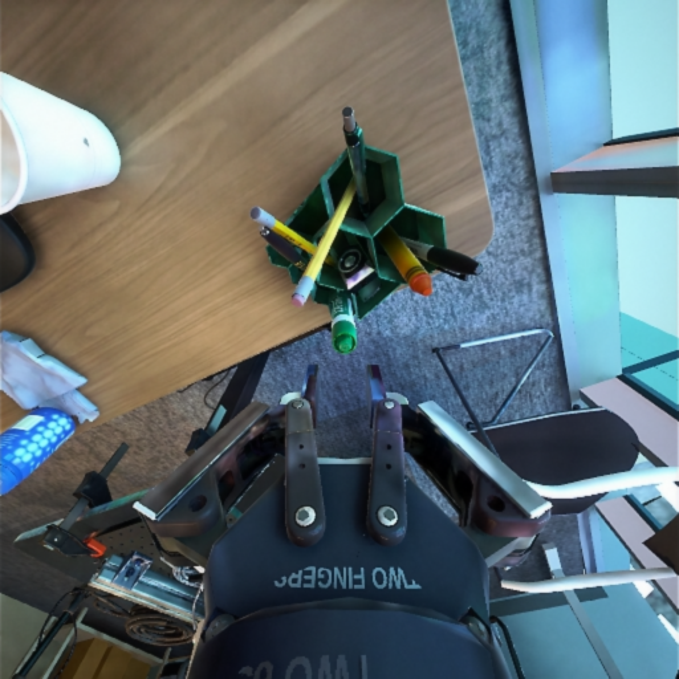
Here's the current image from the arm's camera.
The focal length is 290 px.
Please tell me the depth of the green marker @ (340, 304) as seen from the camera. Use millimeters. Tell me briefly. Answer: I'd say 254 mm.
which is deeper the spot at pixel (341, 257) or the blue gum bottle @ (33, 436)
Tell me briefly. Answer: Looks like the blue gum bottle @ (33, 436).
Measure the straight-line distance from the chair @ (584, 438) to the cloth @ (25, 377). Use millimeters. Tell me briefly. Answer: About 1252 mm.
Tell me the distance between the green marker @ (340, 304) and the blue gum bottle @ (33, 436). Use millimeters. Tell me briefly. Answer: Approximately 420 mm.
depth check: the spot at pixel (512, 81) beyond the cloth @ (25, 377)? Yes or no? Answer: Yes.
